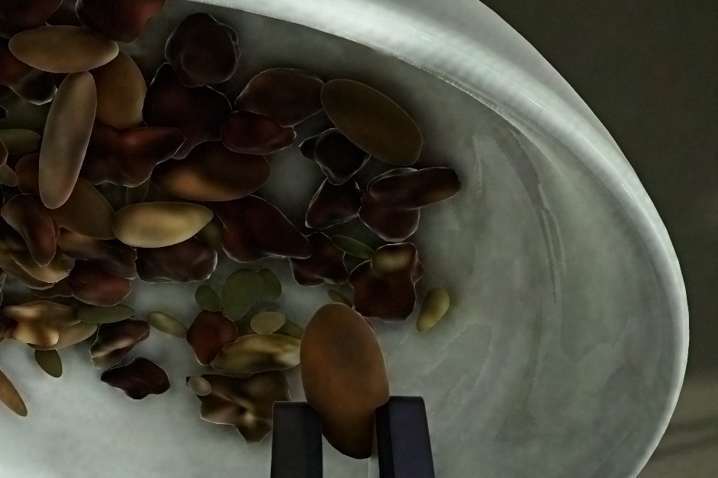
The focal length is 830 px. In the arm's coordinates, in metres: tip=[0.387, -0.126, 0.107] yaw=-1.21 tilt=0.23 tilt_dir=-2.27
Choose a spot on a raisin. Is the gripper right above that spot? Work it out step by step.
Raisin: at (188, 110)
Where the gripper would land: (312, 219)
Gap right in the image ≈ -0.020 m
Gap up in the image ≈ 0.026 m
Image right, in the arm's axes = (cos(yaw), sin(yaw)) = (cos(-1.21), sin(-1.21)) = (0.353, -0.936)
Image up, in the arm's axes = (-sin(yaw), cos(yaw)) = (0.936, 0.353)
Move = gap right × image right + gap up × image up = -0.020 × (0.353, -0.936) + 0.026 × (0.936, 0.353) = (0.017, 0.028) m
Goal = tip + move = (0.387, -0.126) + (0.017, 0.028) = (0.404, -0.098) m
Length of the move = √(0.017² + 0.028²) = 0.033 m
Lined up (within 0.02 m)? 0.033 ≥ 0.02, so no
